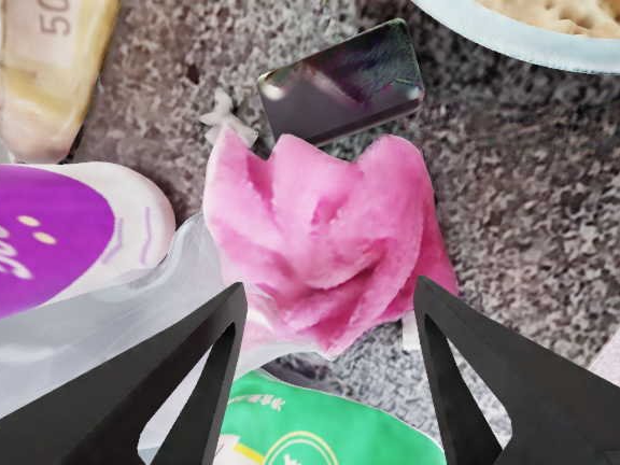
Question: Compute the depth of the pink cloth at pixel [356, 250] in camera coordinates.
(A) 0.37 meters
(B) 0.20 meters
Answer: B

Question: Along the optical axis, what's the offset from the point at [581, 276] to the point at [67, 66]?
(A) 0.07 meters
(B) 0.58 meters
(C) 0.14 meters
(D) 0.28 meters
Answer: A

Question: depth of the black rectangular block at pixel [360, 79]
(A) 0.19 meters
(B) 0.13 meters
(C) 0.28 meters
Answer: A

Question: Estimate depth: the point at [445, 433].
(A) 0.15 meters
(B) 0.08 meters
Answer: B

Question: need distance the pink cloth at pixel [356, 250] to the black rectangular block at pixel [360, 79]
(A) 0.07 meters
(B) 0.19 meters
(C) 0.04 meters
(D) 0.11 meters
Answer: D

